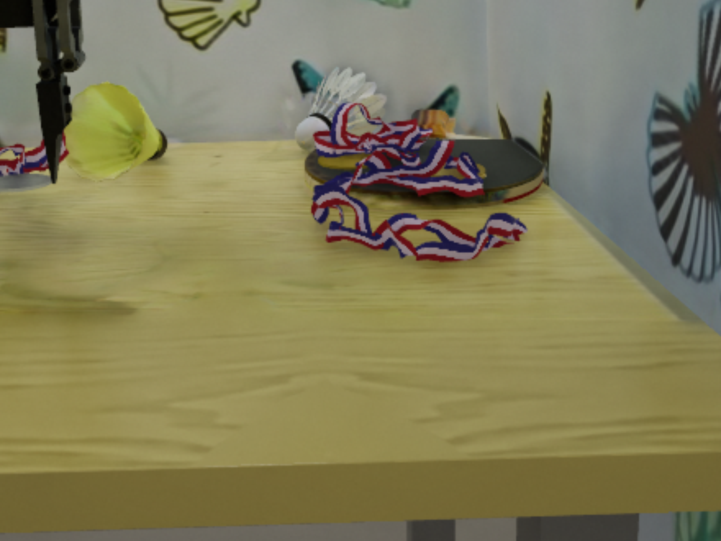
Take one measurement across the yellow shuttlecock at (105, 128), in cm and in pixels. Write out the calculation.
Physical span ~ 6.6 cm
Opposite edges: (86, 88), (126, 172)
Span in pixels = sqrt((126 - 86)**2 + (172 - 88)**2) = 93 px
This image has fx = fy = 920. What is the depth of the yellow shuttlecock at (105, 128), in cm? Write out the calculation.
Distance from the camera = focal length * physical span / span in pixels = 920 * 6.6 / 93 = 65.3 cm
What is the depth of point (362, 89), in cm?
75.5
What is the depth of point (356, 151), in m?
0.63
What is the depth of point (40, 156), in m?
0.57
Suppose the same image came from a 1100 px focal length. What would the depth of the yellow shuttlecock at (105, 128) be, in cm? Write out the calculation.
Distance from the camera = focal length * physical span / span in pixels = 1100 * 6.6 / 93 = 78.1 cm
